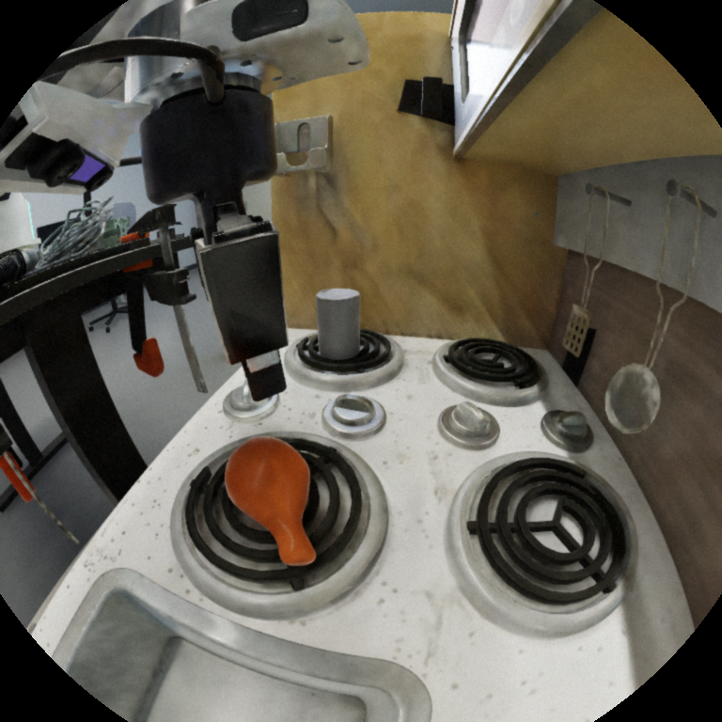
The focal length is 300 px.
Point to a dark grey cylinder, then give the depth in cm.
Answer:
(340, 338), 27.9 cm

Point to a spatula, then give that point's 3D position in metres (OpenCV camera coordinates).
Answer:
(588, 315), at (0.180, -0.036, 0.184)

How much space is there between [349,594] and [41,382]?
378 millimetres

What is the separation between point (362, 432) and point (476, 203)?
0.936 ft

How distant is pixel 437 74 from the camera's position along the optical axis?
0.224m

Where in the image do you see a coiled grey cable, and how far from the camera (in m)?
(82,232), 0.220 m

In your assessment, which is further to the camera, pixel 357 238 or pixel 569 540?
pixel 357 238

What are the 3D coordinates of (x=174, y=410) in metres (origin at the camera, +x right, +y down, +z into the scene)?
(-0.816, 0.216, 1.105)

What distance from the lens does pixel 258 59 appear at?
0.076 meters

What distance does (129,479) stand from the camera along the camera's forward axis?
31.2cm

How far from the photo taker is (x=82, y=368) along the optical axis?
0.243 m

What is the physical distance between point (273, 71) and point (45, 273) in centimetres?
27.2

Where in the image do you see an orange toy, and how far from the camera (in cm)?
(273, 500), 12.3 cm

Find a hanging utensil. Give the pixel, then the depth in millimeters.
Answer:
[627,400], 130 millimeters

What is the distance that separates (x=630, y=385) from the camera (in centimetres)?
13.0

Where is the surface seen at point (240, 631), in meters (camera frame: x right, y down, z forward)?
(-0.056, 0.126, 0.089)

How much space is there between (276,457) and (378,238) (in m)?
0.287

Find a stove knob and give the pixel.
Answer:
[569, 425]

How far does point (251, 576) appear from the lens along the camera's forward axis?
0.104 metres

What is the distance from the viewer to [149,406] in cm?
111.3

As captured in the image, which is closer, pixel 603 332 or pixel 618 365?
pixel 618 365

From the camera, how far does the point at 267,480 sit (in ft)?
0.422

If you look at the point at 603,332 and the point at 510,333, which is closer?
the point at 603,332
